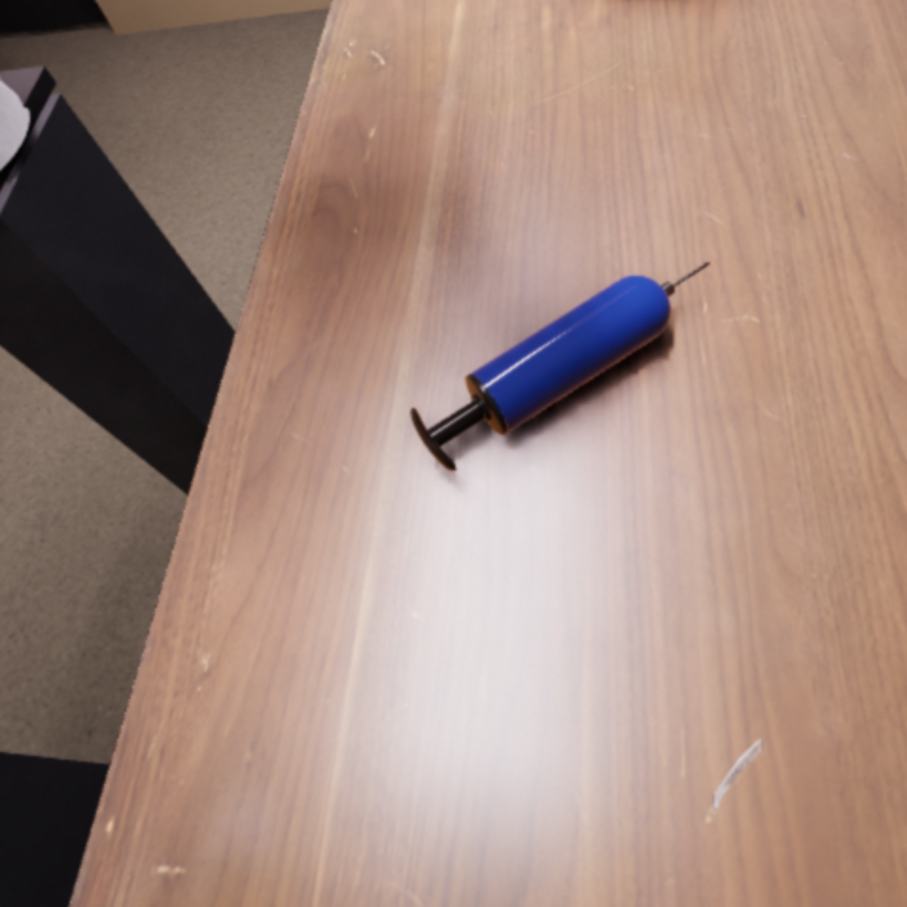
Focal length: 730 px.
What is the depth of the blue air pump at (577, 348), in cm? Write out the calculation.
Physical size ~ 14.4 cm
Edges: (425, 445), (666, 293)
Apparent size = sqrt((666 - 425)**2 + (445 - 293)**2) = 285 px
Distance from the camera = focal length * physical size / apparent size = 730 * 14.4 / 285 = 36.9 cm
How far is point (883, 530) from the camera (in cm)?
32.4
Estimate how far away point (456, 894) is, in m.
0.289
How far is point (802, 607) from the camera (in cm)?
31.5
